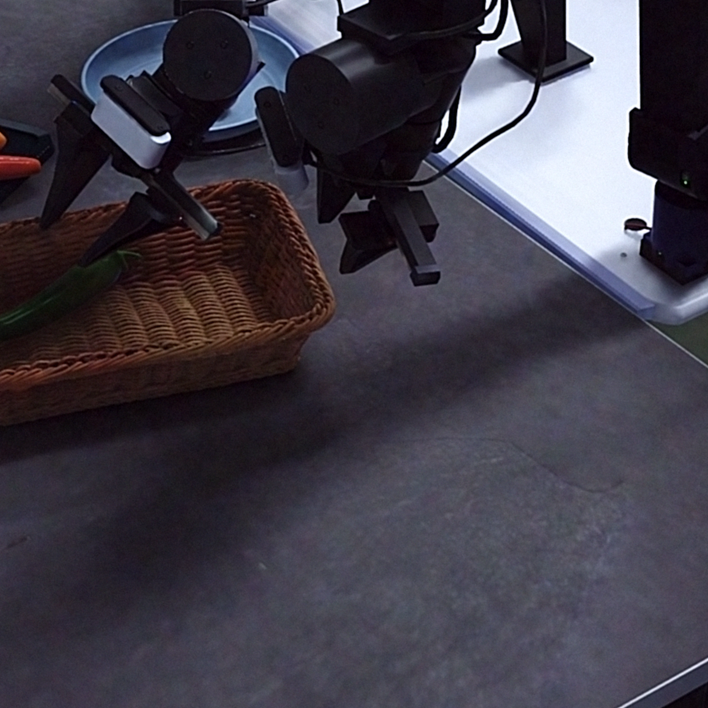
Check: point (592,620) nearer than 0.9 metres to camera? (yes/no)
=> no
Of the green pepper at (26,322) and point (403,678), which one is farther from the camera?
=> green pepper at (26,322)
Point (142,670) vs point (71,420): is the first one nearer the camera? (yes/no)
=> yes
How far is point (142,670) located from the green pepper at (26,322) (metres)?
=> 0.3
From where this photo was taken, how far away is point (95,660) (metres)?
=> 1.3
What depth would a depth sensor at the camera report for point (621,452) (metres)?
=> 1.4
